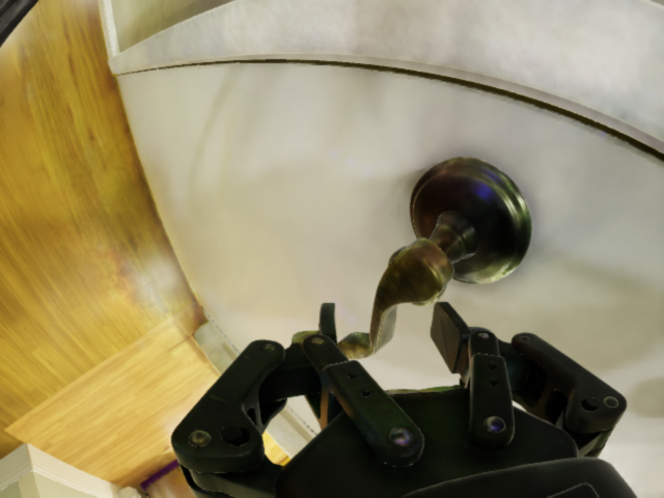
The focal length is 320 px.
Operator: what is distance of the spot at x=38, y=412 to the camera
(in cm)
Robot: Approx. 76.4 cm.
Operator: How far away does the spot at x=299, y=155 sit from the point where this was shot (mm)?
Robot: Approx. 226 mm.
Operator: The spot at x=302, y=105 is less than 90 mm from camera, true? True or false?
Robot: False.
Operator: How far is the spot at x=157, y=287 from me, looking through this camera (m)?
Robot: Approx. 1.033 m.
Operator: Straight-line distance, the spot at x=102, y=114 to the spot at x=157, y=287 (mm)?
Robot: Approx. 633 mm.
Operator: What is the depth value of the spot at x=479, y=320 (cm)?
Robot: Approx. 17.3 cm.
